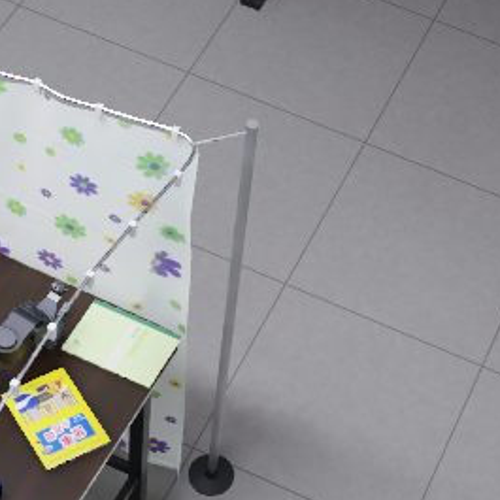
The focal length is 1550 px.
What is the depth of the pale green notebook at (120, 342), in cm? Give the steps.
Real span ≈ 21.0 cm
Edges: (79, 324), (165, 362)
Apparent span = √((165 − 79)² + (362 − 324)²) = 94 px
Distance from the camera = focal length × real span / apparent span = 1550 × 21.0 / 94 = 346.3 cm
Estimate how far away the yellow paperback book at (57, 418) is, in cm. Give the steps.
Real span ≈ 14.1 cm
Edges: (28, 437), (84, 402)
Apparent span = √((84 − 28)² + (437 − 402)²) = 66 px
Distance from the camera = focal length × real span / apparent span = 1550 × 14.1 / 66 = 331.1 cm
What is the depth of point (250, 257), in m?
4.460
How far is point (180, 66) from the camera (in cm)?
486.1
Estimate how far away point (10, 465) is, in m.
3.179
